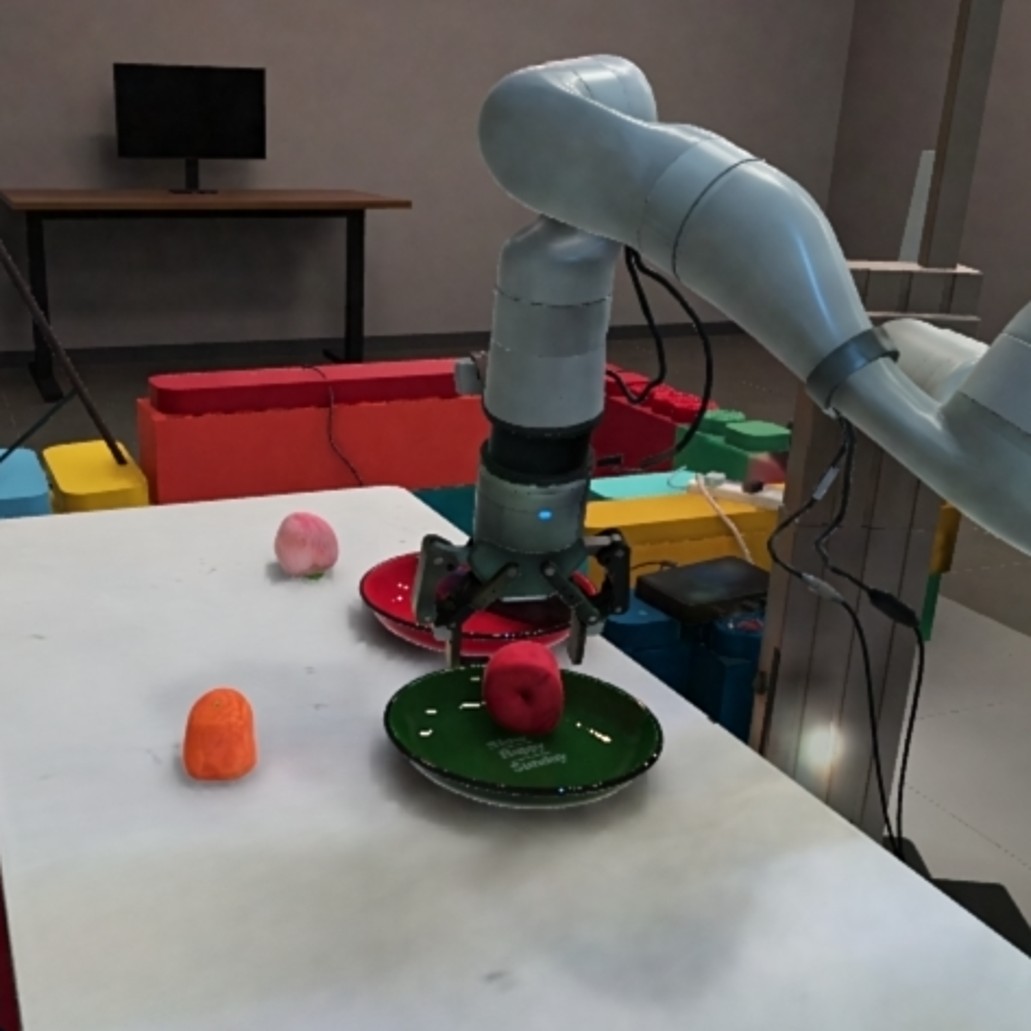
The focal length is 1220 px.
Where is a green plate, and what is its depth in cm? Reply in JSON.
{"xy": [548, 770], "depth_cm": 96.2}
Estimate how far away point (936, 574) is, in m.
2.558
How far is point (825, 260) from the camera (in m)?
0.577
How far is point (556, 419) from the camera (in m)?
0.744
